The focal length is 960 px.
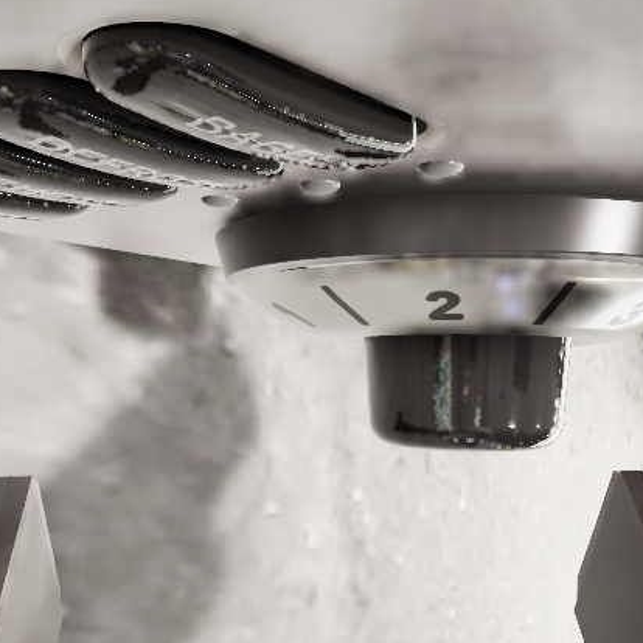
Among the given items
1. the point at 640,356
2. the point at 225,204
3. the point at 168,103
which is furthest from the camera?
the point at 640,356

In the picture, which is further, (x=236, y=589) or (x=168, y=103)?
(x=236, y=589)

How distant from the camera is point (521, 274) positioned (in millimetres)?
77

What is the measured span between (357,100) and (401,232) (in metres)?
0.025

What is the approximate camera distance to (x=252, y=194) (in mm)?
76

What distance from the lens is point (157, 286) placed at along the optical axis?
0.132 metres

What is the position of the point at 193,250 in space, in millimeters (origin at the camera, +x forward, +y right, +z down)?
(107, -14, -8)

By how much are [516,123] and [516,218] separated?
0.020 m

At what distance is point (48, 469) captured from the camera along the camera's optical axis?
0.116 m

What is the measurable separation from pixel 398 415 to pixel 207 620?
0.061 meters

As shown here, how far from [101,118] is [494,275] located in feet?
0.122

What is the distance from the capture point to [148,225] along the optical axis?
0.091 metres

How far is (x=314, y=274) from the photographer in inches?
3.25

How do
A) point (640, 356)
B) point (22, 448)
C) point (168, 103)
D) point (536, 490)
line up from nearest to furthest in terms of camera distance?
point (168, 103)
point (22, 448)
point (536, 490)
point (640, 356)

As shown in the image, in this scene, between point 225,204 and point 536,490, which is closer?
point 225,204

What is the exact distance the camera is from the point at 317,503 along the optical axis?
15.9cm

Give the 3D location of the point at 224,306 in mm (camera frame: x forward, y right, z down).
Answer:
(143, -14, -2)

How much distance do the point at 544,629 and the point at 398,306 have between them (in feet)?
0.558

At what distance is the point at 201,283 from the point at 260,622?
2.10 inches

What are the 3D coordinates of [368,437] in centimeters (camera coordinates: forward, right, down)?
(17.2, 0.8, 2.1)

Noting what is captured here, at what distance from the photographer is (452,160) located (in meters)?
0.064

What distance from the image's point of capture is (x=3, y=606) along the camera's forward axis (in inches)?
3.19

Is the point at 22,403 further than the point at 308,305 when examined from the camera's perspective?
Yes
